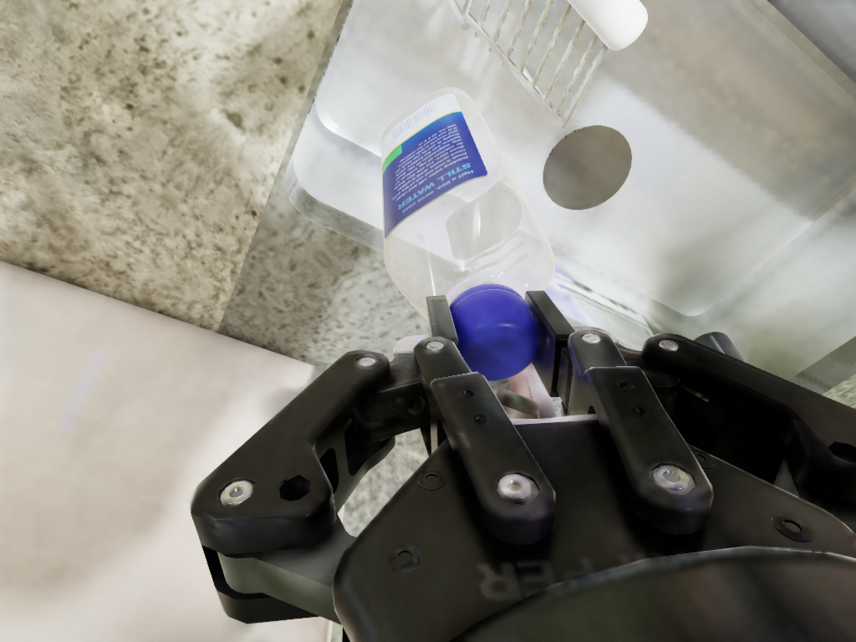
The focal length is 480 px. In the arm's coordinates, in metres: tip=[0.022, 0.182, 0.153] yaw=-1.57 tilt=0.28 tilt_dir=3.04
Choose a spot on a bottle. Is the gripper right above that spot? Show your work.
Bottle: at (460, 213)
Spot straight below the gripper: (453, 156)
Gap right in the picture ≈ -0.008 m
Gap up in the picture ≈ 0.031 m (measured in the arm's xy plane; from this camera angle, the point appears below the landing spot)
Picture right, in the arm's axes = (cos(yaw), sin(yaw)) = (cos(-1.57), sin(-1.57)) = (0.001, -1.000)
Picture up, in the arm's axes = (-sin(yaw), cos(yaw)) = (1.000, 0.001)
Move = gap right × picture right + gap up × picture up = -0.008 × (0.001, -1.000) + 0.031 × (1.000, 0.001) = (0.031, 0.008) m
Goal = tip + move = (0.022, 0.182) + (0.031, 0.008) = (0.053, 0.190) m
Length of the move = √(0.031² + 0.008²) = 0.032 m
Lined up (within 0.02 m)? 0.032 ≥ 0.02, so no
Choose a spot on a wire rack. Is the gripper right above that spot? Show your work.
Wire rack: at (465, 20)
Spot straight below the gripper: (453, 156)
Gap right in the picture ≈ 0.016 m
Gap up in the picture ≈ 0.052 m
Picture right, in the arm's axes = (cos(yaw), sin(yaw)) = (cos(-1.57), sin(-1.57)) = (0.001, -1.000)
Picture up, in the arm's axes = (-sin(yaw), cos(yaw)) = (1.000, 0.001)
Move = gap right × picture right + gap up × picture up = 0.016 × (0.001, -1.000) + 0.052 × (1.000, 0.001) = (0.052, -0.016) m
Goal = tip + move = (0.022, 0.182) + (0.052, -0.016) = (0.074, 0.166) m
Length of the move = √(0.052² + (-0.016)²) = 0.054 m
Lined up (within 0.02 m)? 0.054 ≥ 0.02, so no
